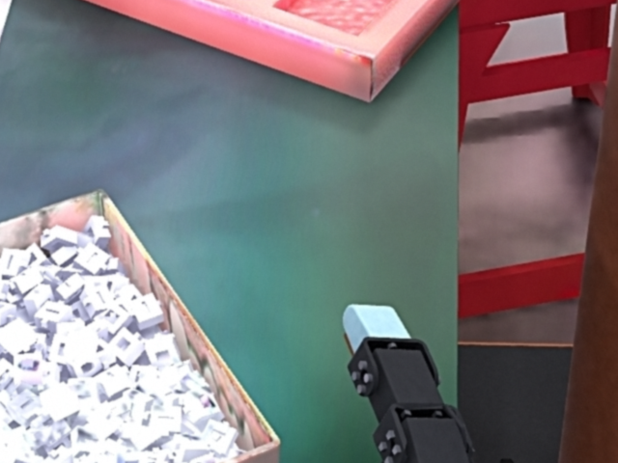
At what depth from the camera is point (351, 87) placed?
1.189 meters

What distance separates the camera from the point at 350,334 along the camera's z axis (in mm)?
783

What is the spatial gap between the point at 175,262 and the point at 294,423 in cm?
14.5

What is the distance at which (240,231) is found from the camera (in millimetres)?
1105

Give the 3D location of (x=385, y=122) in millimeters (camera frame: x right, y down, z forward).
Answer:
(50, -71, 1175)

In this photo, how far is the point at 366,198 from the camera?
3.687 feet

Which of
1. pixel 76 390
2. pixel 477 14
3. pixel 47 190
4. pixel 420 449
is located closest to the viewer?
pixel 420 449

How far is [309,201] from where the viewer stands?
1.123 metres

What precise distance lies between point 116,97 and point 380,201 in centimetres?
20.0

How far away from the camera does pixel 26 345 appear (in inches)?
37.35

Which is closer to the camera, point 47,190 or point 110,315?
point 110,315

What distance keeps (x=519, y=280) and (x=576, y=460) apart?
2.205 ft

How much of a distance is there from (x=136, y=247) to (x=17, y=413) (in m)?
0.124

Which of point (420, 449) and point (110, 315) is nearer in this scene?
point (420, 449)

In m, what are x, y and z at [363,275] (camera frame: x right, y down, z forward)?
(0.032, 0.026, 1.076)

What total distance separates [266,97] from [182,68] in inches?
2.59

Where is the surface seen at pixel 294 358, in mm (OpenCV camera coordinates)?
(-8, 72, 1029)

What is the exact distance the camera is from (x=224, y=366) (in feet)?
3.054

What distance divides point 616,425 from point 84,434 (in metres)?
0.504

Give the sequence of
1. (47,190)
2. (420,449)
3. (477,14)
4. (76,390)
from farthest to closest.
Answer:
1. (477,14)
2. (47,190)
3. (76,390)
4. (420,449)

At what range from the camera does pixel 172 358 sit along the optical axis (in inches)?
38.09

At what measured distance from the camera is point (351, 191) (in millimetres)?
1128

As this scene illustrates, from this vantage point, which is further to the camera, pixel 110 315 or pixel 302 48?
pixel 302 48
